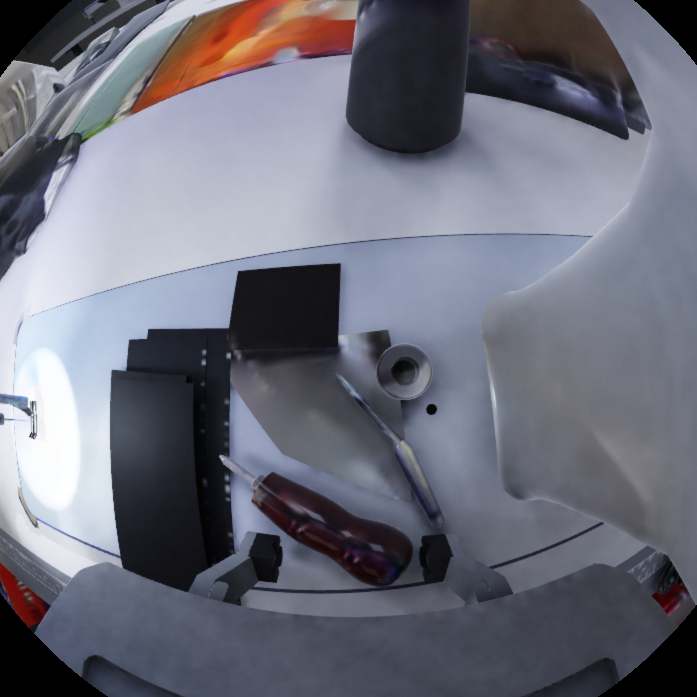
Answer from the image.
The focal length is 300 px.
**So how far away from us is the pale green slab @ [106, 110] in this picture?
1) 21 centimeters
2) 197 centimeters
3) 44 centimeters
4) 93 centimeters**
1

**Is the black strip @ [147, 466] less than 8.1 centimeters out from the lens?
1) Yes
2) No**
2

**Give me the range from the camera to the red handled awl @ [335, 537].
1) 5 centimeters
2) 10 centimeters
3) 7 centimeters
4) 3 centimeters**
2

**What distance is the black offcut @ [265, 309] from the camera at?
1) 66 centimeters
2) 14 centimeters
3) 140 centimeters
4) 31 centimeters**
2

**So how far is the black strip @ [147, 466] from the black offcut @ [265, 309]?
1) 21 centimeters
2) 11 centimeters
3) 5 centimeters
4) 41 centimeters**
2

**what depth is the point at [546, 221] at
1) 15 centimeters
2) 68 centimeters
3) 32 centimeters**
1

